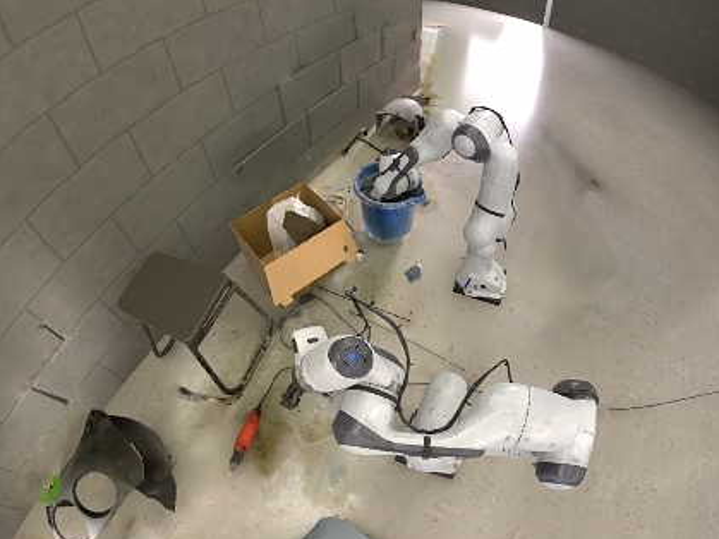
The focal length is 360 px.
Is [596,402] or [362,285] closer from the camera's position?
[596,402]

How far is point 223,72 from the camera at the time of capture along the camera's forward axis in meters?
1.08

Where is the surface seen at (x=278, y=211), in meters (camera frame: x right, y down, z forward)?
(-0.306, -0.221, 1.354)

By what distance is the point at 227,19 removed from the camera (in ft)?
3.17

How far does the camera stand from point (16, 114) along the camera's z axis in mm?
542

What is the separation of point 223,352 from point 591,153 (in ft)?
8.11

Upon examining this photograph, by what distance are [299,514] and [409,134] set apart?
202.5 centimetres

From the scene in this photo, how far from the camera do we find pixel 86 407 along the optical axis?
1069 mm

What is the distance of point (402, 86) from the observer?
2.27 metres

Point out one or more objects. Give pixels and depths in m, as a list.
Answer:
- brown cardboard box (302, 261): 1.260 m
- dark curved shell (151, 472): 0.840 m

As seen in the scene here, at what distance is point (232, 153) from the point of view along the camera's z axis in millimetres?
1301

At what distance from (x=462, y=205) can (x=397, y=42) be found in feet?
3.73

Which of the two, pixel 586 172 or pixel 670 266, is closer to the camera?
pixel 670 266

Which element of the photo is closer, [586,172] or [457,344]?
[457,344]

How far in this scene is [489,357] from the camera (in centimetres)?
126.4

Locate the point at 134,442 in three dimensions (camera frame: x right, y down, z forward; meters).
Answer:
(-0.698, 0.533, 0.889)

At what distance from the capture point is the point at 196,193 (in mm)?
1229

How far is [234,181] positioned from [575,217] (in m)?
1.67
